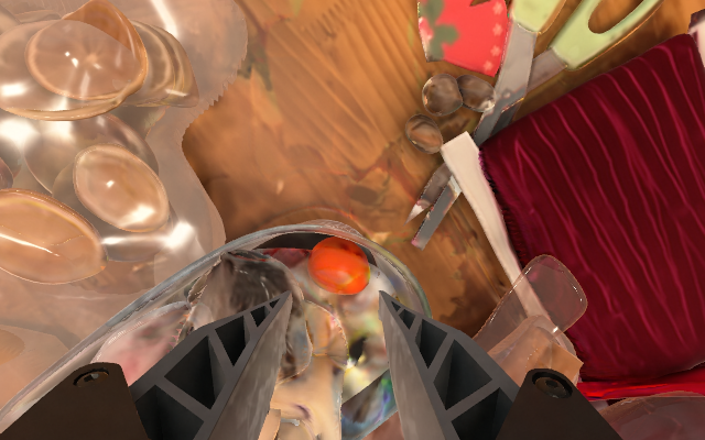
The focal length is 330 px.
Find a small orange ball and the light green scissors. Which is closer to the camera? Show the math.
Small orange ball: at (337, 265), depth ~ 15.0 cm
Light green scissors: at (533, 17), depth ~ 18.8 cm
Depths: 15.0 < 18.8
Answer: small orange ball
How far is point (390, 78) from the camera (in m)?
0.20
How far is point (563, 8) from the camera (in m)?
0.19
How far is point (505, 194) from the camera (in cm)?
19.7
